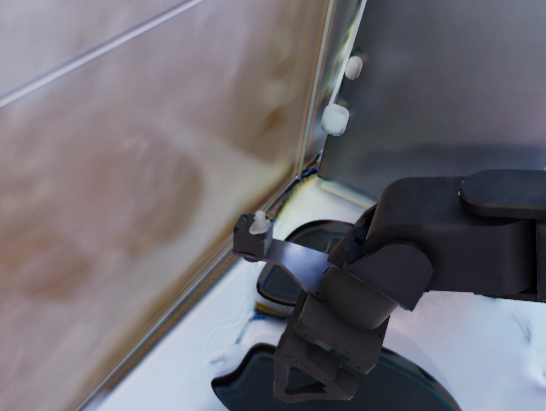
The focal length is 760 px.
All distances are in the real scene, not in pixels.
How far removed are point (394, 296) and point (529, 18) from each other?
0.522 m

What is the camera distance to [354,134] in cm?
108.8

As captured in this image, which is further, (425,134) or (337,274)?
(425,134)

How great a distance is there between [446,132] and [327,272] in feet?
1.655

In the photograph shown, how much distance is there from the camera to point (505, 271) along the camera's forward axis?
495 mm

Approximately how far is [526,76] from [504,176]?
0.489 meters

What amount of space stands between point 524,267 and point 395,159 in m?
0.591

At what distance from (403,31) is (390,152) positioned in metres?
0.176

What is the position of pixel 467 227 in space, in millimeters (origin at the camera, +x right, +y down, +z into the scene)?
(122, 14, 483)

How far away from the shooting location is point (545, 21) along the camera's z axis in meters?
0.897

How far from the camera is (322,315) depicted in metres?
0.559

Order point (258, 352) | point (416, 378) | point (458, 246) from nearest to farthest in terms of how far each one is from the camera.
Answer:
point (458, 246) → point (416, 378) → point (258, 352)

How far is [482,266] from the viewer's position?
497mm

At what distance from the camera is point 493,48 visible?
0.940 meters

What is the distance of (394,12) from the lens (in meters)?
0.975

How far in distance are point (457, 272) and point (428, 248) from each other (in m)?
0.026

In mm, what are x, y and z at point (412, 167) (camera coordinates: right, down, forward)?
(196, -53, 1071)

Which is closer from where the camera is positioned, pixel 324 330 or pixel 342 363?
pixel 324 330

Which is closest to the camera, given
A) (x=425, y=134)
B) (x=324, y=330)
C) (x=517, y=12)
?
(x=324, y=330)

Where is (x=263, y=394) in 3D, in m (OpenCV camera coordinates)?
(-0.009, 0.195, 0.791)

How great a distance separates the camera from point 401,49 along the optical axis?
99.4cm

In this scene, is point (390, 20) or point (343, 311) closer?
point (343, 311)

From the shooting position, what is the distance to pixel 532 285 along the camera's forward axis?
0.511 metres
